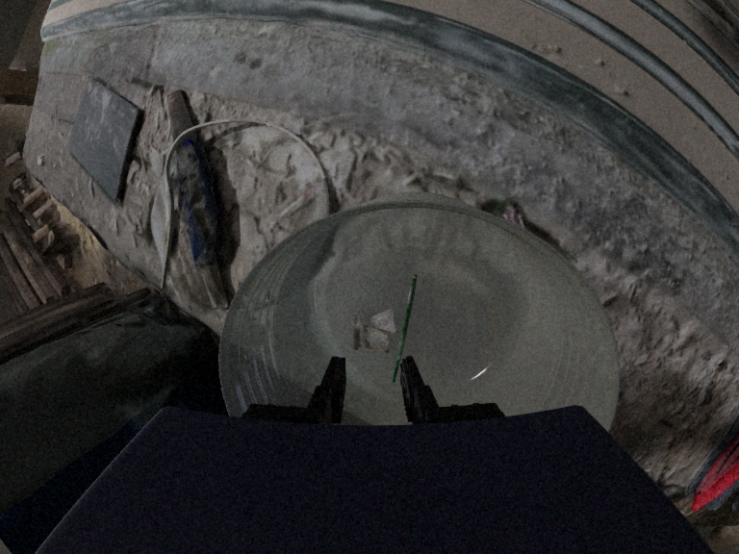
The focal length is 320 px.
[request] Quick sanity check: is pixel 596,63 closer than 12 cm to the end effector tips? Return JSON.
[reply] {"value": false}
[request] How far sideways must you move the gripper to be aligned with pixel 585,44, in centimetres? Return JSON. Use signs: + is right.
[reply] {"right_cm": 15.1}
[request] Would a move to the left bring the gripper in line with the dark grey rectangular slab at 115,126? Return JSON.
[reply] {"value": true}
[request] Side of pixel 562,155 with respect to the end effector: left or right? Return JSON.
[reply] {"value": "right"}
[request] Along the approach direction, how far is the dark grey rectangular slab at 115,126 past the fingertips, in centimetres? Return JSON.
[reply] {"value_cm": 15.4}
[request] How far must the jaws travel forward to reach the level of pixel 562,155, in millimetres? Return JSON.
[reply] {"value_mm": 48}
